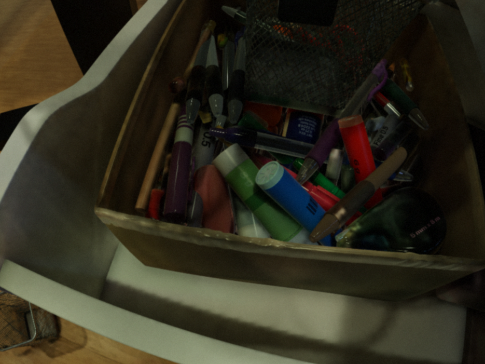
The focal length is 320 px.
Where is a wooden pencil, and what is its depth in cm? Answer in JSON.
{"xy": [167, 131], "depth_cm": 19.5}
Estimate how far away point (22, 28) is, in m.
0.822
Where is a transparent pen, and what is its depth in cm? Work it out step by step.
Location: (274, 142)
Edges: (209, 129), (311, 149)
Size in pixels = sqrt((311 - 209)^2 + (149 - 129)^2) = 104 px
Physical size: about 6.4 cm
Depth = focal length * physical size / size in pixels = 320 * 6.4 / 104 = 19.7 cm
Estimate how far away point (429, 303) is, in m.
0.233
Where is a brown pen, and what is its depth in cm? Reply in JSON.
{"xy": [371, 182], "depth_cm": 18.4}
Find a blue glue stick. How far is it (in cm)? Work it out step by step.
Location: (294, 192)
Edges: (279, 205), (299, 184)
Size in pixels = sqrt((299 - 279)^2 + (205 - 184)^2) = 29 px
Physical size: about 1.5 cm
Depth = focal length * physical size / size in pixels = 320 * 1.5 / 29 = 16.6 cm
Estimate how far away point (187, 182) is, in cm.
18.0
